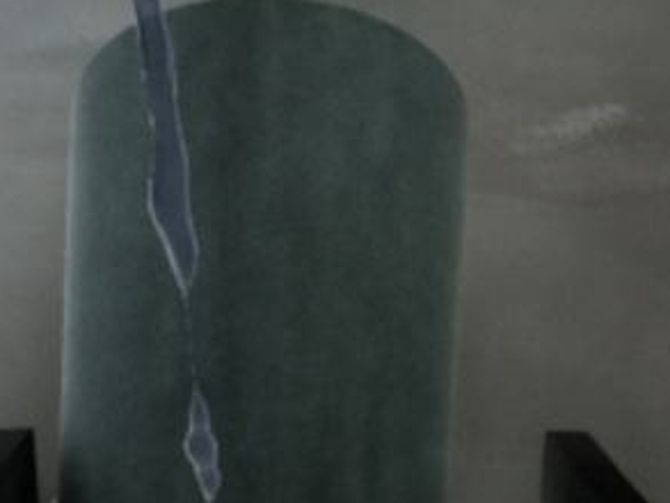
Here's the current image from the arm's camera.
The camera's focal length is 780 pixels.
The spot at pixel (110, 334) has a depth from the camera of 4.8 inches.
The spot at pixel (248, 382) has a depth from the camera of 4.4 inches.
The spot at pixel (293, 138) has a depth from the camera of 5.0 inches.
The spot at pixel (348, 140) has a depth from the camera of 5.1 inches.
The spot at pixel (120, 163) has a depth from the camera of 5.2 inches.
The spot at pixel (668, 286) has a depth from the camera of 8.5 inches.
